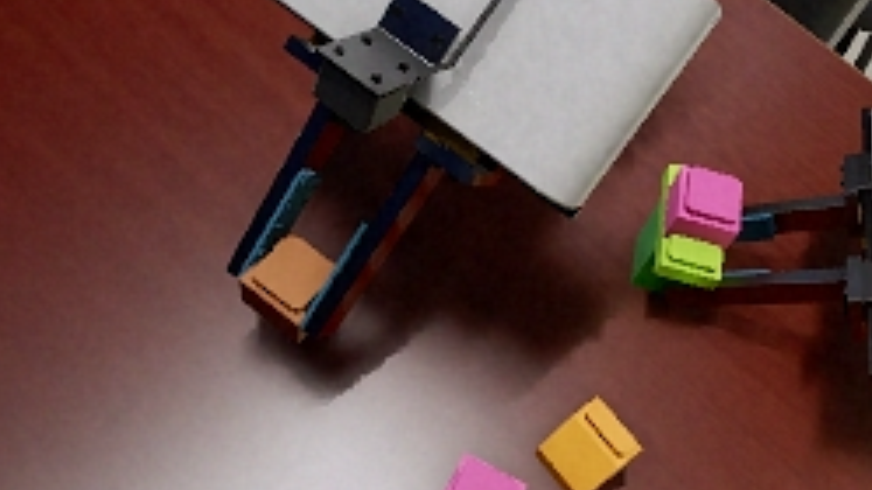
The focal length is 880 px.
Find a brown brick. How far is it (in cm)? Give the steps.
Position in the image: (281, 288)
Edge pixels: (263, 318), (316, 252)
Size in pixels = √((316 − 263)² + (318 − 252)²) = 85 px
Real size ≈ 3.5 cm
Depth = focal length × real size / size in pixels = 880 × 3.5 / 85 = 36.2 cm
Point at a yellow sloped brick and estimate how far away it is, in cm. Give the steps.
Position in the image: (579, 456)
Edge pixels: (554, 479), (619, 423)
Size in pixels = √((619 − 554)² + (479 − 423)²) = 86 px
Real size ≈ 4.2 cm
Depth = focal length × real size / size in pixels = 880 × 4.2 / 86 = 43.0 cm
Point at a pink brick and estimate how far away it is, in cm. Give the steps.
Position in the image: (709, 197)
Edge pixels: (666, 198), (738, 215)
Size in pixels = √((738 − 666)² + (215 − 198)²) = 74 px
Real size ≈ 3.6 cm
Depth = focal length × real size / size in pixels = 880 × 3.6 / 74 = 42.8 cm
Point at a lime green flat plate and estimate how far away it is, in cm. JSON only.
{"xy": [702, 257], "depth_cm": 43.0}
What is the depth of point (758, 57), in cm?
58.1
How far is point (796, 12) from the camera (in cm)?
68.4
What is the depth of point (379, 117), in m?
0.302
